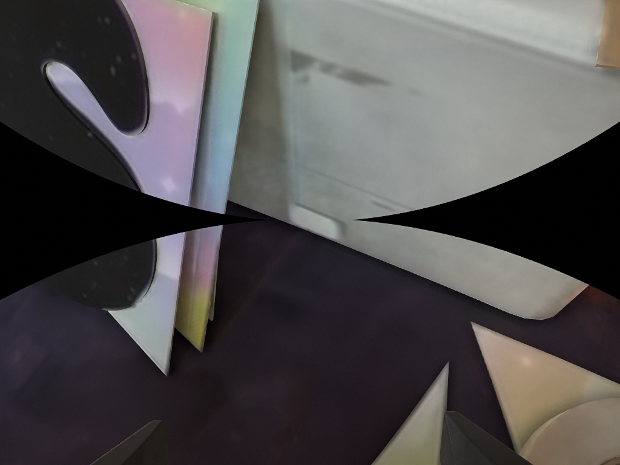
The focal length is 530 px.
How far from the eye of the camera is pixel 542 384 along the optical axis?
30.6 centimetres

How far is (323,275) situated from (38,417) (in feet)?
0.613

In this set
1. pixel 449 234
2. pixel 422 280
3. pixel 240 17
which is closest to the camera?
pixel 449 234

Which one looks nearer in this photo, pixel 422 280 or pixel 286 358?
pixel 286 358

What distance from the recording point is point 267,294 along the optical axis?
1.105 feet

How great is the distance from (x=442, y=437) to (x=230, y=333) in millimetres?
218

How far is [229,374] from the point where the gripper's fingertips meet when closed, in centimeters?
19.7

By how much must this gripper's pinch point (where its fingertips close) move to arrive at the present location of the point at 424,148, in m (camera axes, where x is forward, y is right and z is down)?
(0.107, 0.052, -0.086)

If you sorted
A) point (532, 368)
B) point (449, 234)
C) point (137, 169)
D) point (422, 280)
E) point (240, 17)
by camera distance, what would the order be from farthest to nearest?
point (422, 280) > point (532, 368) > point (137, 169) > point (240, 17) > point (449, 234)

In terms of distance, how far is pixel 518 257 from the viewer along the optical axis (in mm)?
269

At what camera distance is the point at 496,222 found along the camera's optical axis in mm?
18

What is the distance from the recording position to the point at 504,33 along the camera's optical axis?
16.9 cm

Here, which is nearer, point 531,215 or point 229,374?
point 531,215

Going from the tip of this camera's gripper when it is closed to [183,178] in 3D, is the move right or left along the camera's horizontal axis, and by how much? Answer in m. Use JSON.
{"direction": "left", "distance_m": 0.056}

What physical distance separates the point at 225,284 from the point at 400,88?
7.23 inches

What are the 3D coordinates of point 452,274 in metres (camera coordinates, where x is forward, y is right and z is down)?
(0.315, 0.085, 0.025)

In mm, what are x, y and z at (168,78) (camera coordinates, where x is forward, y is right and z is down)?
(218, -58, -64)

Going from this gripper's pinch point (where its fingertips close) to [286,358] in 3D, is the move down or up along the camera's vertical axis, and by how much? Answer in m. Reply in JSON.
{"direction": "down", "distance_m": 0.027}

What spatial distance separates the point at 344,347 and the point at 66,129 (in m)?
0.193

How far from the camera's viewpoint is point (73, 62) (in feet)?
0.760

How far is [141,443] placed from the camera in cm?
10.8

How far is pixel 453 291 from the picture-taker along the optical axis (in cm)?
33.6

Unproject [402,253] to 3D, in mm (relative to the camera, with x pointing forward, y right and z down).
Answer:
(321, 57, 13)

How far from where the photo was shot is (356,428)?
0.298m

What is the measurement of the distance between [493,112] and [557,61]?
0.107ft

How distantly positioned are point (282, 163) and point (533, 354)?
0.612 ft

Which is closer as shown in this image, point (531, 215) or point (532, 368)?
point (531, 215)
